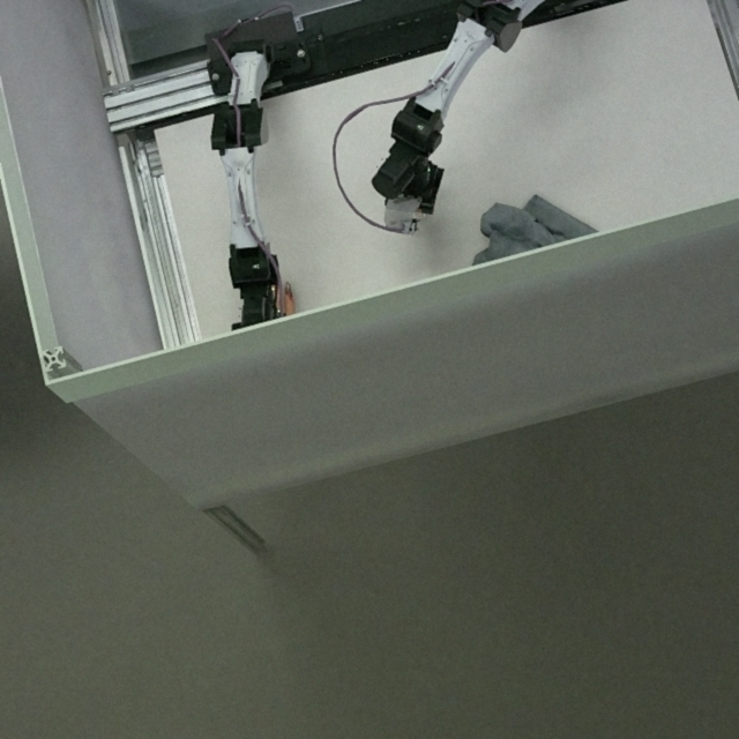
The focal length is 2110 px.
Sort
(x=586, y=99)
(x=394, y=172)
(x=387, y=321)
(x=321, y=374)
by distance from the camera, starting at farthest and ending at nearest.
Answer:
(x=586, y=99) → (x=394, y=172) → (x=321, y=374) → (x=387, y=321)

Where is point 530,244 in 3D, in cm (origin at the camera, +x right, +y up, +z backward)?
(30.1, 23.4, -395.3)

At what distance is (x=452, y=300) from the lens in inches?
118.87

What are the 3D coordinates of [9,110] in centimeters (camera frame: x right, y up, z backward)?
(-53.3, 38.4, -313.1)

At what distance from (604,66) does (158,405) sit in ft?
4.367

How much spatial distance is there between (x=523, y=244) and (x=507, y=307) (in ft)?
2.629

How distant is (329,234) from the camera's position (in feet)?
13.290

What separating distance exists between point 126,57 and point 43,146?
0.882 meters

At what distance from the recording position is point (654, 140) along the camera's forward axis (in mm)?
4026

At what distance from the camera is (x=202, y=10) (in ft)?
13.721

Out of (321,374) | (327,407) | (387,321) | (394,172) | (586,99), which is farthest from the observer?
(586,99)

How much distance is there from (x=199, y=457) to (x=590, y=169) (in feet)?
3.241

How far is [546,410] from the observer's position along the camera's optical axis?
3908 millimetres

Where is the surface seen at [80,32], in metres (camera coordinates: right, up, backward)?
(-0.558, 0.650, -4.080)

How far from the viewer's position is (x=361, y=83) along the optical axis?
411.2 cm

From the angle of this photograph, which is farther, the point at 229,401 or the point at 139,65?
the point at 139,65

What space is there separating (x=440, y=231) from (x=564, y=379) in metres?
0.486

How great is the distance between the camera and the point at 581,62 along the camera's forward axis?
4075 millimetres

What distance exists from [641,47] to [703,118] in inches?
7.32

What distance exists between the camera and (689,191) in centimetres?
399.6

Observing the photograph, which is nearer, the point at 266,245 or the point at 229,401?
the point at 229,401

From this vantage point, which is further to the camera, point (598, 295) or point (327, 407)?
point (327, 407)

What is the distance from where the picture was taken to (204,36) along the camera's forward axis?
415.6 cm
